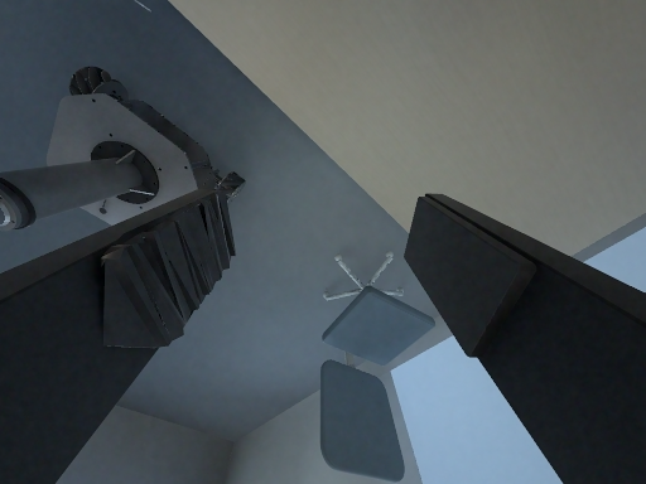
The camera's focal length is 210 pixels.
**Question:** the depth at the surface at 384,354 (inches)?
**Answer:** 47.0

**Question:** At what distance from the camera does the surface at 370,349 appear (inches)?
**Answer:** 46.1

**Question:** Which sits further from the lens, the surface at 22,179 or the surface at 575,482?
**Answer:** surface at 22,179

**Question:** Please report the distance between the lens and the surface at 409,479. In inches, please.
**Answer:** 48.4

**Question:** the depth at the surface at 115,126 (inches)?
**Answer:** 30.3

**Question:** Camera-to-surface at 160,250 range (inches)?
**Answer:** 1.8

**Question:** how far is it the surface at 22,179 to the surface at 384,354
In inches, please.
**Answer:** 60.7

